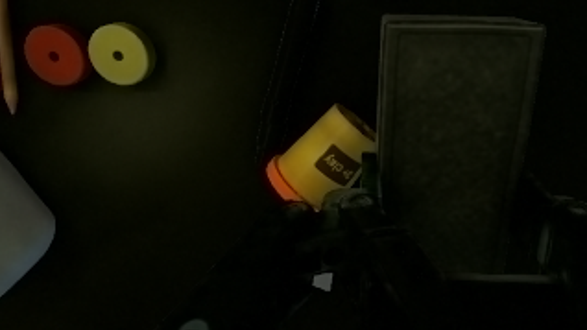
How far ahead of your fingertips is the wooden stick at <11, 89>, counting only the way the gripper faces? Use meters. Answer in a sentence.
Along where the gripper points, the separation between its tips and the wooden stick at <11, 89> is 0.10 meters.
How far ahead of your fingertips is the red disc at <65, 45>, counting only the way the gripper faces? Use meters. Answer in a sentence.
Along where the gripper points, the separation between its tips and the red disc at <65, 45> is 0.09 meters.
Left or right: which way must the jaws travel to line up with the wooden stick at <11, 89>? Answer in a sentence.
To bring the tool in line with the wooden stick at <11, 89>, nudge it left.
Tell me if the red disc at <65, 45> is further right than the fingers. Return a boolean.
false
